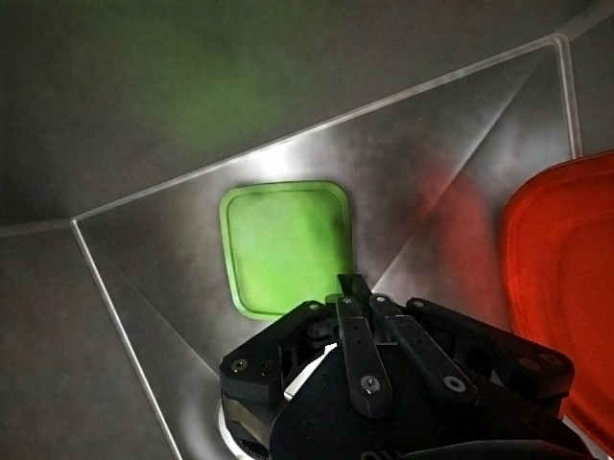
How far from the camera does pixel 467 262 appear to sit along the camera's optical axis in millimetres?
150

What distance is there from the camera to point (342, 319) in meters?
0.098

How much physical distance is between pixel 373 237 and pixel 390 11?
120 mm

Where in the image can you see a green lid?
(295, 242)

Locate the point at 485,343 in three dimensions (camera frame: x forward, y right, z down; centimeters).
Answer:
(9.0, 7.3, 4.7)

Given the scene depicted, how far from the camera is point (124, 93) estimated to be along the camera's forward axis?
65 mm

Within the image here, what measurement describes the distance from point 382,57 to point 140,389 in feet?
1.097

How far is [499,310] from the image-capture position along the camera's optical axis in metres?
0.152

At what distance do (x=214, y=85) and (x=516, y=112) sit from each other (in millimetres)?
164

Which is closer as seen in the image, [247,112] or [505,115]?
[247,112]

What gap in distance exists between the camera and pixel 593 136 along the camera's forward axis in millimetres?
115

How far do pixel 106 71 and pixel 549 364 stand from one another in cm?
16.2

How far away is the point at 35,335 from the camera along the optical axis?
16.7 cm

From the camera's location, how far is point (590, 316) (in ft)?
0.364

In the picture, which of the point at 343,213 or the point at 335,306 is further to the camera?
the point at 343,213

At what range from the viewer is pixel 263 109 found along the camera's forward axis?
103 mm

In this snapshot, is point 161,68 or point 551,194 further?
point 551,194

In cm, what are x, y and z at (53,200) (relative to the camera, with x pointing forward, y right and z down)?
(14.0, -16.2, -1.9)
